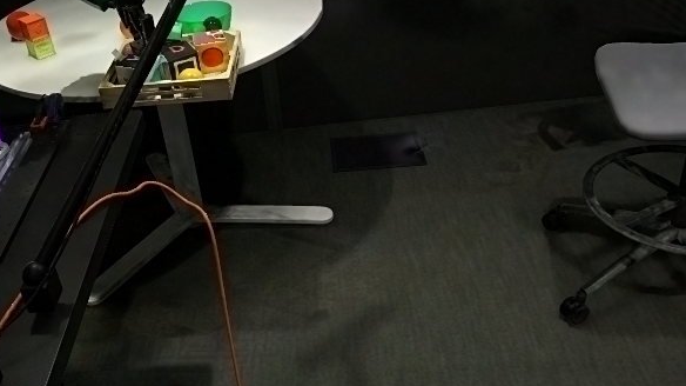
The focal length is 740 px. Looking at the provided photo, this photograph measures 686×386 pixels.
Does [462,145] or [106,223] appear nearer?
[106,223]

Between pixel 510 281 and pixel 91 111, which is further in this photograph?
pixel 91 111

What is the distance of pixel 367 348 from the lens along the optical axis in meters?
2.01

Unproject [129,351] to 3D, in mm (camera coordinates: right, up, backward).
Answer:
(-599, -444, -2034)

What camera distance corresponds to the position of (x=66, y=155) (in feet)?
4.67

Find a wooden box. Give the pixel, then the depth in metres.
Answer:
(217, 80), 1.621 metres

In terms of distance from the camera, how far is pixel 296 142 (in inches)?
115.98

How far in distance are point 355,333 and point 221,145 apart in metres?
1.20

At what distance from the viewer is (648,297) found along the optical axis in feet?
7.00

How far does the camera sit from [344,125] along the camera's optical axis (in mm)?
3043

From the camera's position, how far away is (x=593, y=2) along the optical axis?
112.78 inches

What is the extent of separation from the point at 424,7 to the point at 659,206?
1.19 m

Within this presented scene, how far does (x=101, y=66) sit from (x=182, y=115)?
1.516 feet

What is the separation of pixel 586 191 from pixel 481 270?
1.255ft

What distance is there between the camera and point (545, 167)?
2.70 m

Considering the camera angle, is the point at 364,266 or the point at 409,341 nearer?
the point at 409,341

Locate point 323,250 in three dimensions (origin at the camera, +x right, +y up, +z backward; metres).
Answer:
(-0.065, -0.182, -2.371)

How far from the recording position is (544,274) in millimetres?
2227
